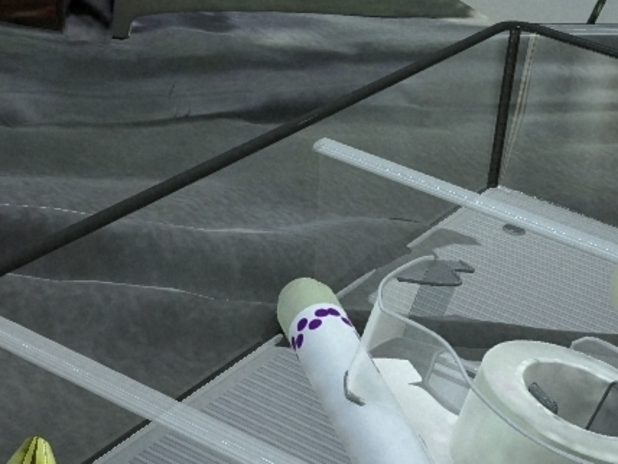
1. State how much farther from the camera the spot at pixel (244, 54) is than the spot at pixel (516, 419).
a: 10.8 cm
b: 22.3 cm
b
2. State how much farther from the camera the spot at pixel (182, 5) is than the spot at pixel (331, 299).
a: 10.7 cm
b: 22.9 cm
b
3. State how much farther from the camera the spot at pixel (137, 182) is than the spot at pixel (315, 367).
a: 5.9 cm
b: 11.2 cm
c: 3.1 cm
b
